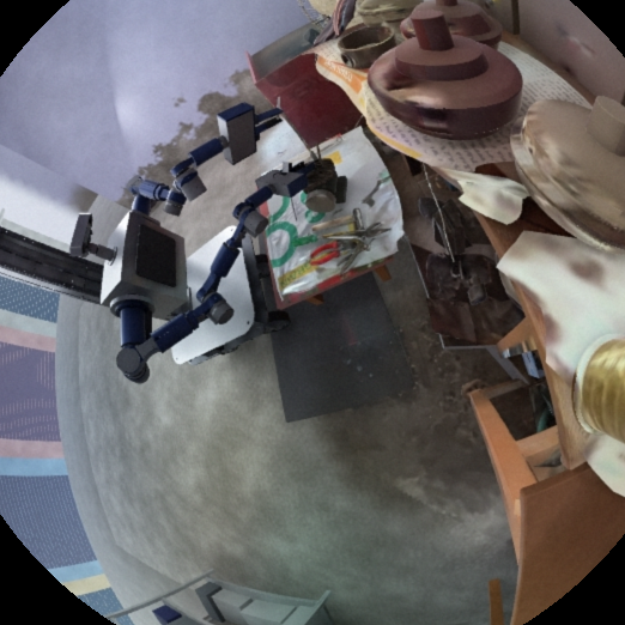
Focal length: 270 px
The grey engine block at x=328, y=193 is how far from the camera? Roughly 33.2 inches
Tell me how far into the scene the stained white sheet at x=565, y=293 sits, measured from the camera. Roughly 7.1 inches
Compute the depth of the maroon fan motor at x=424, y=80 in camera coordinates. Roughly 8.1 inches
What distance is the spot at pixel x=587, y=360 from the camera at? Roughly 6.0 inches
